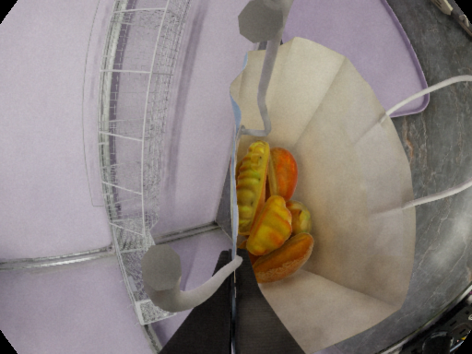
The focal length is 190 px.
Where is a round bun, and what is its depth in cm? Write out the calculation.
Location: (284, 178)
Edges: (267, 174), (297, 174)
Apparent size = 297 - 267 = 30 px
True size ≈ 4.8 cm
Distance = focal length · true size / apparent size = 190 · 4.8 / 30 = 30.4 cm
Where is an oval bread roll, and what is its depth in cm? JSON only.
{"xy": [292, 258], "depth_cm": 23.4}
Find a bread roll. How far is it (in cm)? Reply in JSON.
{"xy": [265, 231], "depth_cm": 23.6}
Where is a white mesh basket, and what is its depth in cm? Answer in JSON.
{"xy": [162, 314], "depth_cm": 36.9}
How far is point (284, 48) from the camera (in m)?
0.141
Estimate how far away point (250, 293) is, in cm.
6.2
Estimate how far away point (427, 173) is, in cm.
20.7
